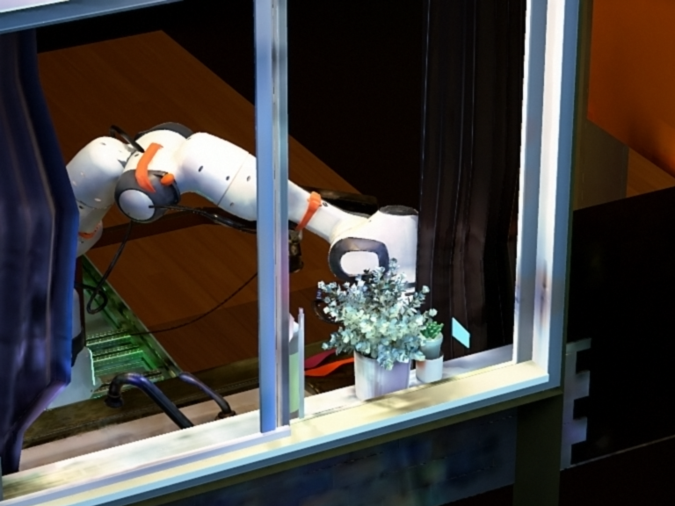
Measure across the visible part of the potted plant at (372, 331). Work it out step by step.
Real size ≈ 20.3 cm
Edges: (323, 348), (436, 311)
Size in pixels = √((436 - 323)² + (348 - 311)²) = 119 px
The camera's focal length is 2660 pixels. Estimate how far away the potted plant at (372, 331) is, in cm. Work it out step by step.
Depth = focal length · real size / size in pixels = 2660 · 20.3 / 119 = 453.8 cm
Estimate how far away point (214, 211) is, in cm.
538.8
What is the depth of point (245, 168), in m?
4.750
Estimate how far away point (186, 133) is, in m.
4.857
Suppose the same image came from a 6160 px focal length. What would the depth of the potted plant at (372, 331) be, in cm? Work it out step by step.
Depth = focal length · real size / size in pixels = 6160 · 20.3 / 119 = 1050.8 cm
